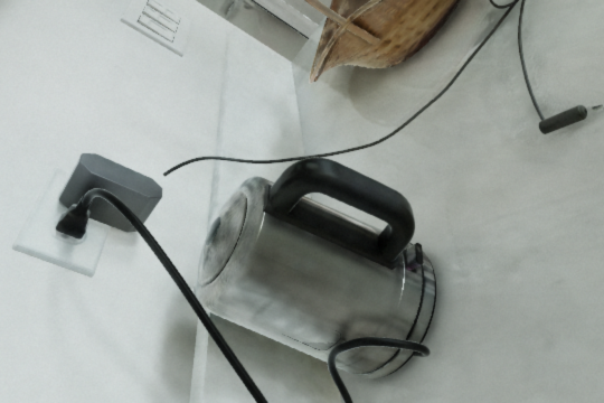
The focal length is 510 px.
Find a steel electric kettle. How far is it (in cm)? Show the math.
Pixel: (343, 265)
Edge pixels: (218, 213), (422, 300)
Size in the image = √((422 - 218)² + (300 - 213)²) = 222 px
Actual size ≈ 19.3 cm
Depth = focal length × actual size / size in the image = 510 × 19.3 / 222 = 44.3 cm
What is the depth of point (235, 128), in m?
0.777
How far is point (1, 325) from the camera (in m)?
0.388
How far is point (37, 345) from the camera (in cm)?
39.4
